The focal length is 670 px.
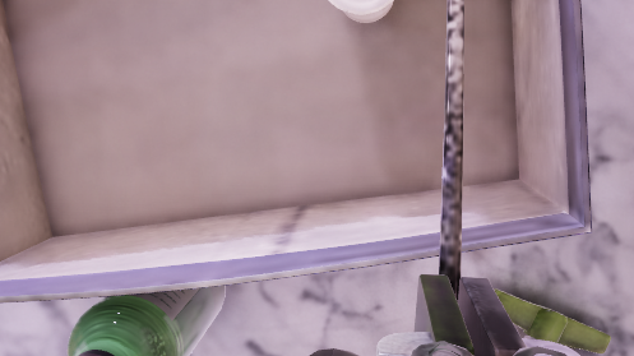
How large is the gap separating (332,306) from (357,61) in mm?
136

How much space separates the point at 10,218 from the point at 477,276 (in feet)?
0.815

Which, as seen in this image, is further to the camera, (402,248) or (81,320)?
(81,320)

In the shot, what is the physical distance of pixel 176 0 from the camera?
0.353m

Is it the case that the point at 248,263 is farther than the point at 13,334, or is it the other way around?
the point at 13,334

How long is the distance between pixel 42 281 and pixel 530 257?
0.243m

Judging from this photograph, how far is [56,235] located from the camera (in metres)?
0.379

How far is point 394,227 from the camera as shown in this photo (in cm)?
28.7

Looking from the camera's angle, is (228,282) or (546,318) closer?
(228,282)

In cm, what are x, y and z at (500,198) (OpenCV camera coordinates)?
(8.6, 1.0, 31.0)

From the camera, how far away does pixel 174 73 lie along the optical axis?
359 mm

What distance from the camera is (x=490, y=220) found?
27.2cm

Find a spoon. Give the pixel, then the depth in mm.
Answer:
(454,126), 160 mm

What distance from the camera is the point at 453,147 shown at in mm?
160

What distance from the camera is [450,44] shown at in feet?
0.521

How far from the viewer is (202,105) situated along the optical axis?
360 millimetres

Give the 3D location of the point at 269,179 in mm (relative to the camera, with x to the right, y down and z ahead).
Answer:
(-26, 1, 363)

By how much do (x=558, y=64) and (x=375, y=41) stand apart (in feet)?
0.366
